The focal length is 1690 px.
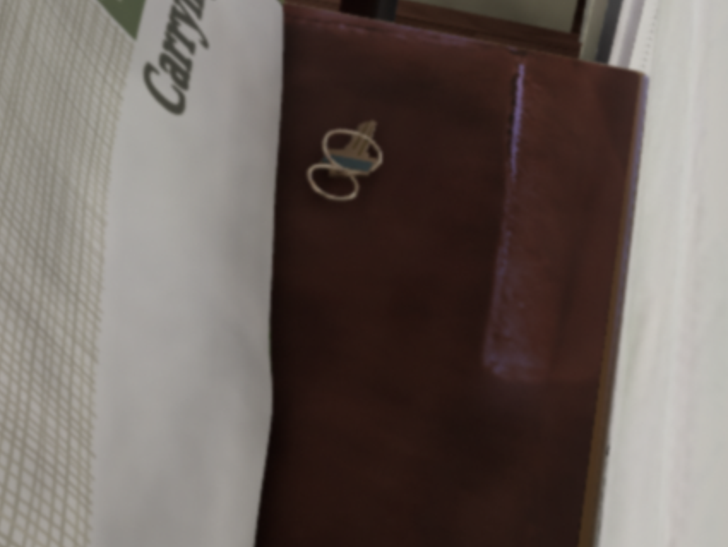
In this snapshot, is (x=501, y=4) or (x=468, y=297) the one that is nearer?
(x=468, y=297)

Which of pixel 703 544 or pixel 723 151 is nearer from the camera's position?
pixel 703 544

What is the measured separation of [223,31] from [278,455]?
0.714 feet

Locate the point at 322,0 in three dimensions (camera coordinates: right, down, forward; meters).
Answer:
(-0.060, -0.398, 2.461)

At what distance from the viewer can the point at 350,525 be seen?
56.7 centimetres

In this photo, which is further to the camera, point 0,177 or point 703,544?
point 0,177

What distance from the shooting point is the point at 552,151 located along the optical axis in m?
0.770

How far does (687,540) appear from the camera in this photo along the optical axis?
33.7 cm

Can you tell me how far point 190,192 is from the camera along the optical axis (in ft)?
2.054

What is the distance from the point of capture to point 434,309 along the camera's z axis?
2.186 feet

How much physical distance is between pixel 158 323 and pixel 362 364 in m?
0.112

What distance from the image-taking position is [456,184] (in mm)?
739

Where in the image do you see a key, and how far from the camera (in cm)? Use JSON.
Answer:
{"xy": [364, 165], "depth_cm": 73.8}

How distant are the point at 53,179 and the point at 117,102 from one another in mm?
86

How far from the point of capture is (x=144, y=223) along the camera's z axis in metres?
0.583

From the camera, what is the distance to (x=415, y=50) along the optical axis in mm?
829

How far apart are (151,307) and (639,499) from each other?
228 millimetres

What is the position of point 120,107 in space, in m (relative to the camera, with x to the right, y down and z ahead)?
(-0.089, -0.061, 0.616)
